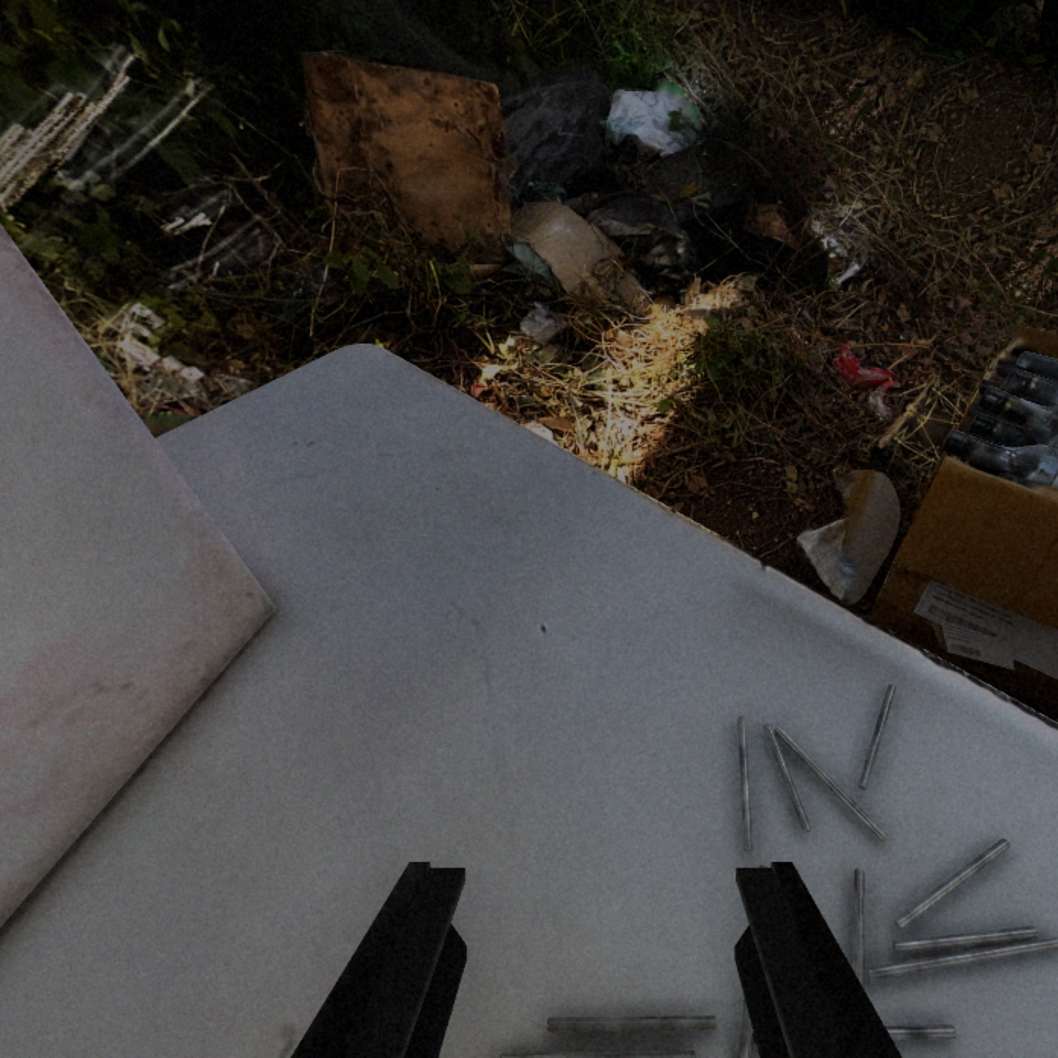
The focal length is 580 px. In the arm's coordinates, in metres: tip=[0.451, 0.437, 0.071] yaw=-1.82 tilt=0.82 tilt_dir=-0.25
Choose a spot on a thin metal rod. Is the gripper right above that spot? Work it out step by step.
Thin metal rod: at (689, 1020)
Going straight down, the gripper lands at: (603, 935)
Gap right in the image ≈ 0.023 m
Gap up in the image ≈ -0.018 m
Image right, in the arm's axes = (cos(yaw), sin(yaw)) = (cos(-1.82), sin(-1.82)) = (-0.247, -0.969)
Image up, in the arm's axes = (-sin(yaw), cos(yaw)) = (0.969, -0.247)
Move = gap right × image right + gap up × image up = 0.023 × (-0.247, -0.969) + (-0.018) × (0.969, -0.247) = (-0.023, -0.018) m
Target = tip + move = (0.451, 0.437) + (-0.023, -0.018) = (0.428, 0.419) m
Distance to move = √((-0.023)² + (-0.018)²) = 0.029 m
Lined up (within 0.02 m)? 0.029 ≥ 0.02, so no
